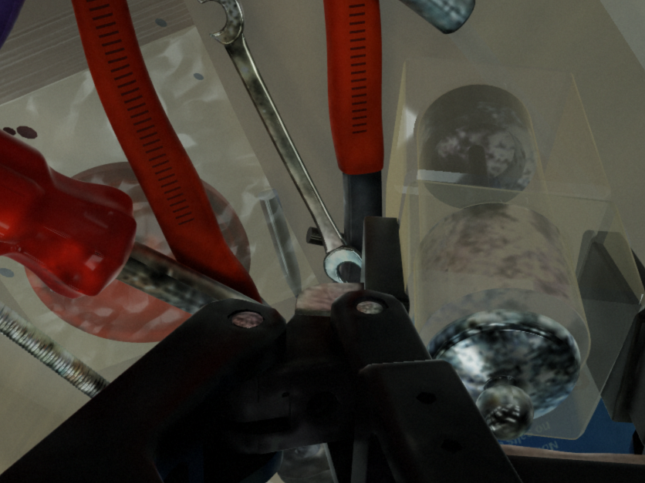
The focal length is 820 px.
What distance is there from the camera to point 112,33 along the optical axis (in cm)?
17.2

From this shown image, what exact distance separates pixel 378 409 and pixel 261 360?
0.079ft

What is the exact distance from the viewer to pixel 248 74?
0.20 m

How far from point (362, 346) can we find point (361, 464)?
0.02 m

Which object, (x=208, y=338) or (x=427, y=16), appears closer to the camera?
(x=208, y=338)

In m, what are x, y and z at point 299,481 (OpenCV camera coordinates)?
(-0.008, 0.083, 0.283)

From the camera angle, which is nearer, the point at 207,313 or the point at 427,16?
the point at 207,313

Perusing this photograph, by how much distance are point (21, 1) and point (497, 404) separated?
0.383 ft

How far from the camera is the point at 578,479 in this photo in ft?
0.31

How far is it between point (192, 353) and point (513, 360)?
0.06 m

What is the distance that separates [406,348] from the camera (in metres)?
0.12

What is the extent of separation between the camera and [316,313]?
13.7cm

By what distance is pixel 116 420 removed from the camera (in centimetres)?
9.8

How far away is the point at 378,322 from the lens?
122 millimetres

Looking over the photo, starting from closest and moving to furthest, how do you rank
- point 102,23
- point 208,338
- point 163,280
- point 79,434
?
1. point 79,434
2. point 208,338
3. point 102,23
4. point 163,280

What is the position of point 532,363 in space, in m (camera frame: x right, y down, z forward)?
(0.036, 0.021, 0.139)

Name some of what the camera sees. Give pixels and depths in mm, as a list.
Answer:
- large pliers [106, 25]: 171 mm
- metal rod [63, 365]: 237 mm
- red screwdriver [81, 223]: 182 mm

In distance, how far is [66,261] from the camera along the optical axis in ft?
0.60
